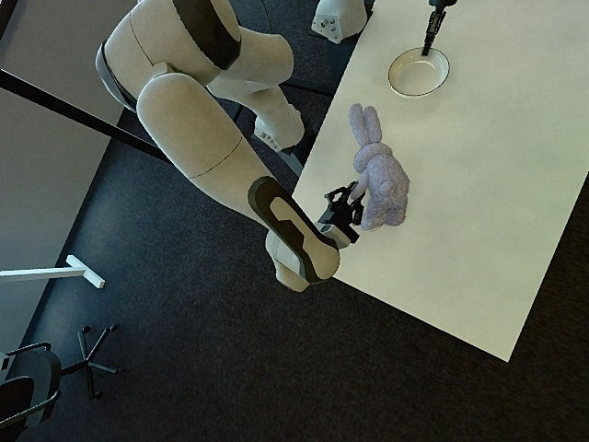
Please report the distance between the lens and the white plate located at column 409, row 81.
about 755mm
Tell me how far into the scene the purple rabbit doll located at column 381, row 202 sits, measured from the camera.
about 598mm
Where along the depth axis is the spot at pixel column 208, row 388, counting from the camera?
about 1691mm
